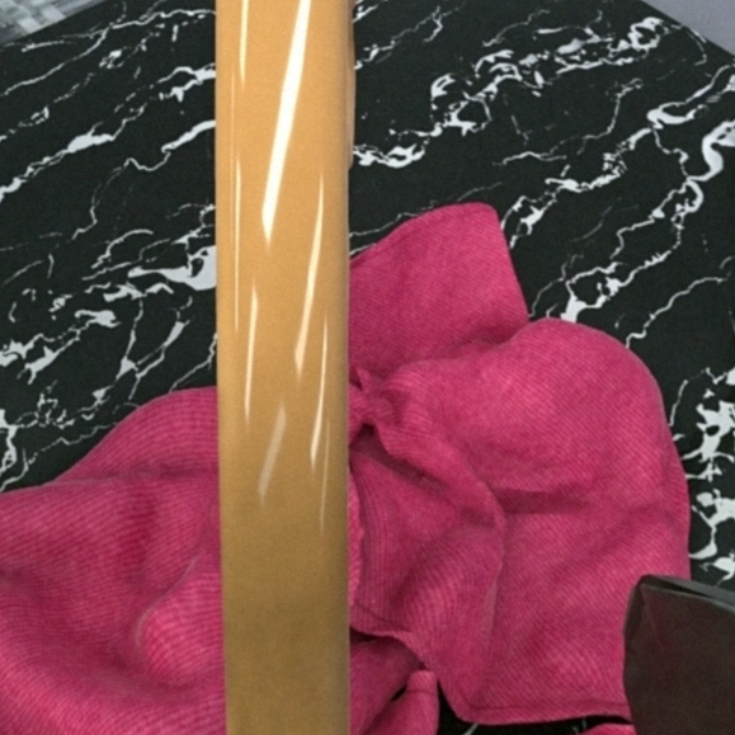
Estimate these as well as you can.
More than 5 centimeters between the camera and the spot at column 244, row 660? Reply YES or NO.
YES
Tell me which of the orange hanger near column 267, row 547 and the spot at column 397, row 587 is more distant from the lens.
the spot at column 397, row 587
Depth estimate for the spot at column 304, row 149, please. (in centimetres)
around 8.8 centimeters
Say the depth of the spot at column 509, row 484. (in centimetres)
around 42.2 centimeters
How far from the camera would you say the spot at column 728, row 679 is? (in centimetres)
around 7.2 centimeters
Find the depth of the spot at column 324, row 42. (in centimetres)
around 8.8 centimeters
Distance of the spot at column 443, row 284 from camera < 20 centimeters? Reply YES or NO.
NO
